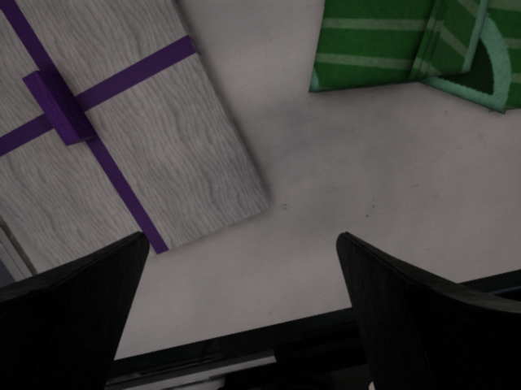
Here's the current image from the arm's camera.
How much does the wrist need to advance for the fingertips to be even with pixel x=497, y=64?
0.160 meters from the fingertips.

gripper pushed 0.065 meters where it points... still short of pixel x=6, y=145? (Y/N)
Y

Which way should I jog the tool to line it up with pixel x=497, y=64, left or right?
For pixel x=497, y=64, it's right.

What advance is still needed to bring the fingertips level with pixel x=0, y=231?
Close to 0.114 meters.

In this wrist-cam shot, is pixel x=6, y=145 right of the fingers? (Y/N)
N

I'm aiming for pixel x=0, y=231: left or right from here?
Confirmed: left.

